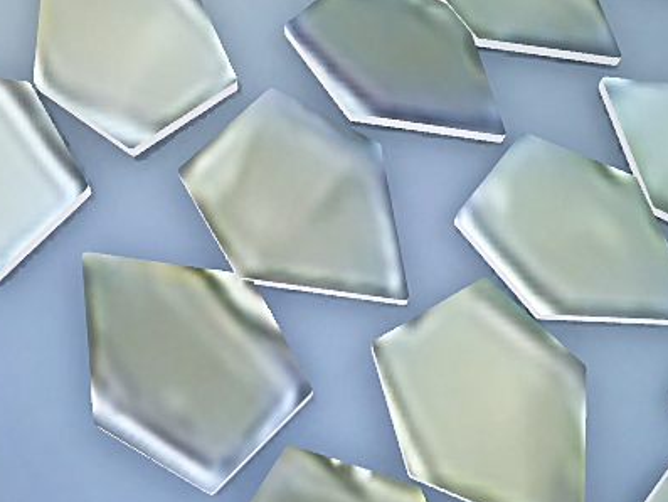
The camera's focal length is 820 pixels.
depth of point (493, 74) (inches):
8.2
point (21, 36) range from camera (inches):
7.7
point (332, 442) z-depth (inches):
6.7
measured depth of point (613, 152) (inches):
8.0
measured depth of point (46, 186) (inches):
7.1
